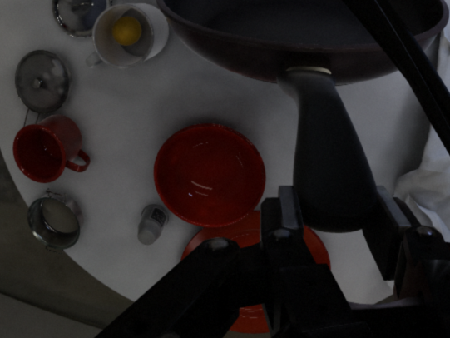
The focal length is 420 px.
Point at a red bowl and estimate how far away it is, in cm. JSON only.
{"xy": [215, 179], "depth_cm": 65.7}
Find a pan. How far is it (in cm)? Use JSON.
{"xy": [227, 1], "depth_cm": 52.9}
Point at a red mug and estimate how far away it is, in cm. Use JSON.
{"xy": [35, 141], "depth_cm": 62.2}
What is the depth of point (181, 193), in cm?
64.5
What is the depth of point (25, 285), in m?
1.650
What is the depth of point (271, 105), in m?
0.624
